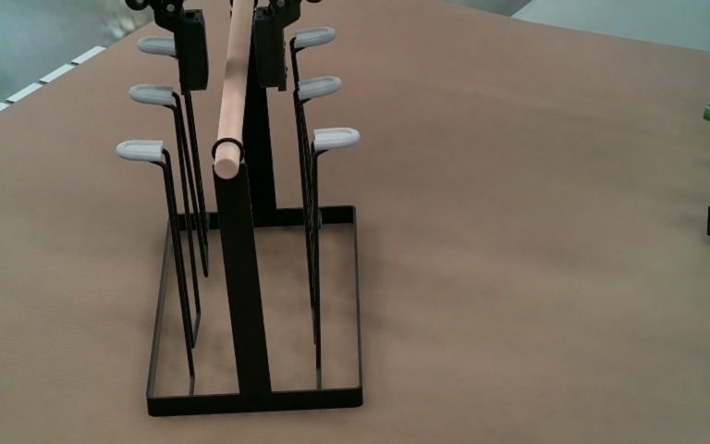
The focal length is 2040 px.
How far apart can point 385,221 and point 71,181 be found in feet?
0.794

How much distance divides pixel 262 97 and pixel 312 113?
0.210 meters

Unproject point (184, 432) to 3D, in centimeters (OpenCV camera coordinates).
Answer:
(-10.1, 12.5, 121.4)

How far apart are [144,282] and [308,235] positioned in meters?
0.146

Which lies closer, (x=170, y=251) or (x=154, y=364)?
(x=154, y=364)

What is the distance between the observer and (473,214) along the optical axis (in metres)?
1.429

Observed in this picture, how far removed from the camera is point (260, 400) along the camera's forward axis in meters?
1.224

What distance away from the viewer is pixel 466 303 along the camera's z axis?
1.326 metres

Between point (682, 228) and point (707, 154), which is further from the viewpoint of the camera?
point (707, 154)

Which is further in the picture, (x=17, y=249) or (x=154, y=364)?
(x=17, y=249)

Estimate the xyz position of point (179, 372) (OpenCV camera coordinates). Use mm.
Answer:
(-109, 94, 1271)

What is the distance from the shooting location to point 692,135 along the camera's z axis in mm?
1518

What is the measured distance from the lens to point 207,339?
51.25 inches

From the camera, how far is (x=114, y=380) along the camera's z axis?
4.152ft

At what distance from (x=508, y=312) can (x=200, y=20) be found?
27.9 cm

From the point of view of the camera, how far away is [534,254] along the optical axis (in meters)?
1.376

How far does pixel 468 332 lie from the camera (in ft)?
4.251
